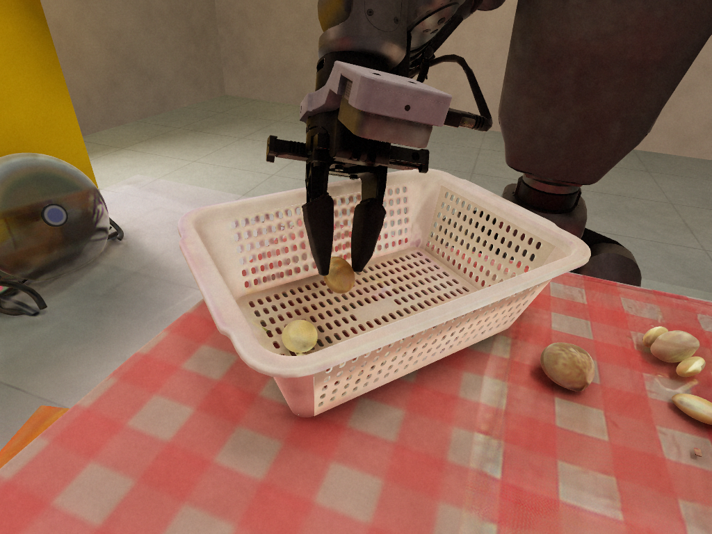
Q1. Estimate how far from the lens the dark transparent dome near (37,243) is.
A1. approximately 158.6cm

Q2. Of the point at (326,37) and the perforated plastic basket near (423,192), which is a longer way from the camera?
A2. the perforated plastic basket near (423,192)

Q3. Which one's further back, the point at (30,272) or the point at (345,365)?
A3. the point at (30,272)

